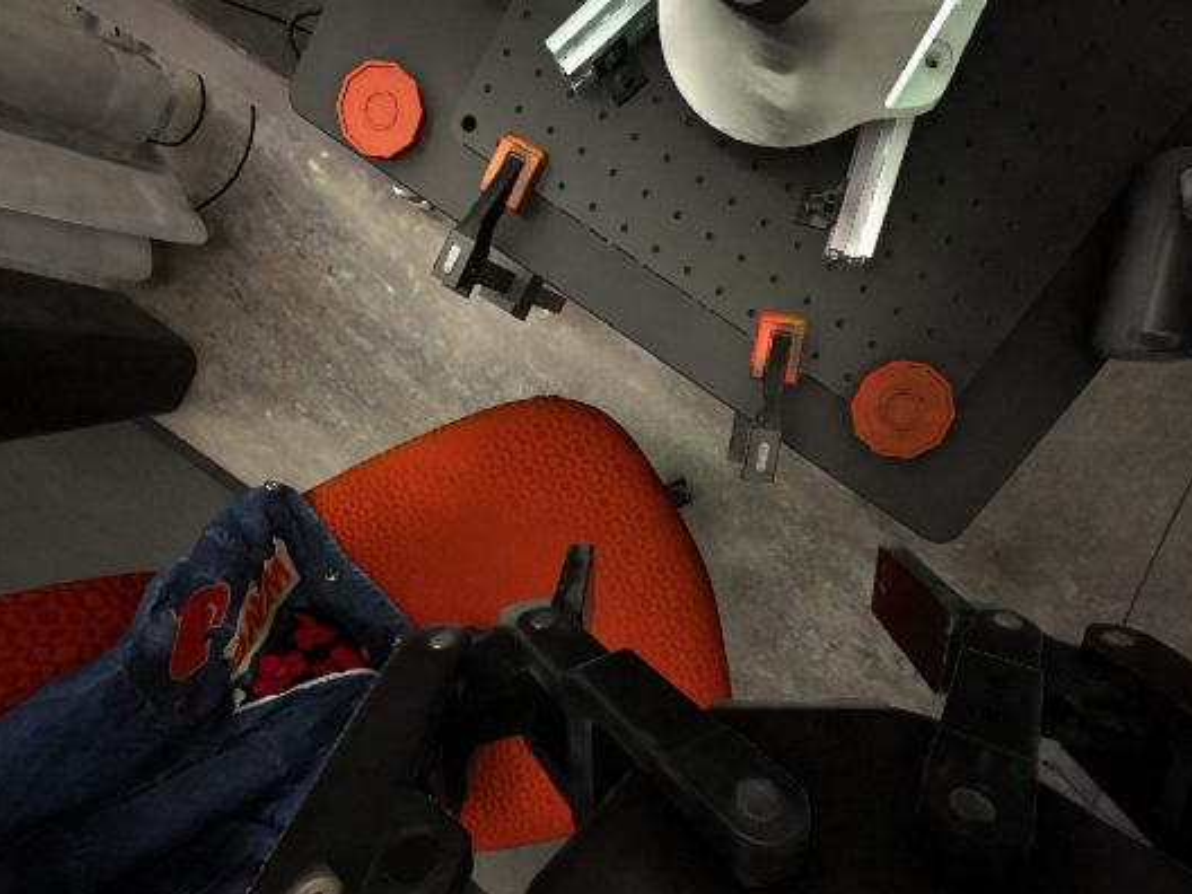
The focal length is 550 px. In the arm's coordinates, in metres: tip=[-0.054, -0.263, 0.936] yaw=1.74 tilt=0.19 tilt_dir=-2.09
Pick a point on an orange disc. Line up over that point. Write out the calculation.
Orange disc: pixel (917, 416)
Going straight down, the gripper lands at: (718, 400)
Gap right in the image: about 0.123 m
Gap up in the image: about 0.030 m, ignoring height (the point only appears below the landing spot because of the viewpoint)
Image right, in the arm's axes = (cos(yaw), sin(yaw)) = (cos(1.74), sin(1.74)) = (-0.168, 0.986)
Image up, in the arm's axes = (-sin(yaw), cos(yaw)) = (-0.986, -0.168)
Move = gap right * image right + gap up * image up = 0.123 * (-0.168, 0.986) + 0.030 * (-0.986, -0.168) = (-0.050, 0.116) m
Target = tip + move = (-0.054, -0.263) + (-0.050, 0.116) = (-0.104, -0.147) m
Length of the move = sqrt((-0.050)^2 + 0.116^2) = 0.126 m
Lined up before the move (within 0.02 m)? 0.126 >= 0.02, so no
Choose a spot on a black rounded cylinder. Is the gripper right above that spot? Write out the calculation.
Black rounded cylinder: pixel (1157, 242)
Going straight down, the gripper lands at: (718, 400)
Gap right in the image: about 0.231 m
Gap up in the image: about 0.129 m
Image right, in the arm's axes = (cos(yaw), sin(yaw)) = (cos(1.74), sin(1.74)) = (-0.168, 0.986)
Image up, in the arm's axes = (-sin(yaw), cos(yaw)) = (-0.986, -0.168)
Move = gap right * image right + gap up * image up = 0.231 * (-0.168, 0.986) + 0.129 * (-0.986, -0.168) = (-0.166, 0.206) m
Target = tip + move = (-0.054, -0.263) + (-0.166, 0.206) = (-0.220, -0.057) m
Length of the move = sqrt((-0.166)^2 + 0.206^2) = 0.265 m
Lined up (within 0.02 m)? 0.265 >= 0.02, so no
